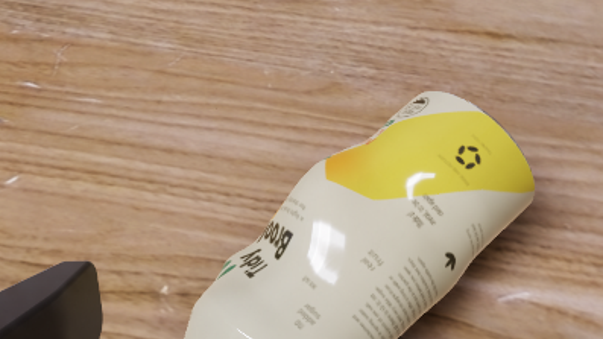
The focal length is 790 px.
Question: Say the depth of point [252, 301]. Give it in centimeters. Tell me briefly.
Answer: Point [252, 301] sits 28.4 cm from the camera.

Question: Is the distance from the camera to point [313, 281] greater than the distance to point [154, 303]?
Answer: Nope

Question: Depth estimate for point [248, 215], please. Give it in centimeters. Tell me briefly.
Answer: Point [248, 215] lies at roughly 36.3 cm from the camera.

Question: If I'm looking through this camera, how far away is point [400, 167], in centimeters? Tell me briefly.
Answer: Point [400, 167] lies at roughly 29.8 cm from the camera.

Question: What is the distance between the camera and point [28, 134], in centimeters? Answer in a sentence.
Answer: The estimated depth of point [28, 134] from the camera is 38.9 cm.

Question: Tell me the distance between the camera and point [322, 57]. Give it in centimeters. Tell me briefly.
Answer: The scene depth at point [322, 57] is 40.1 cm.

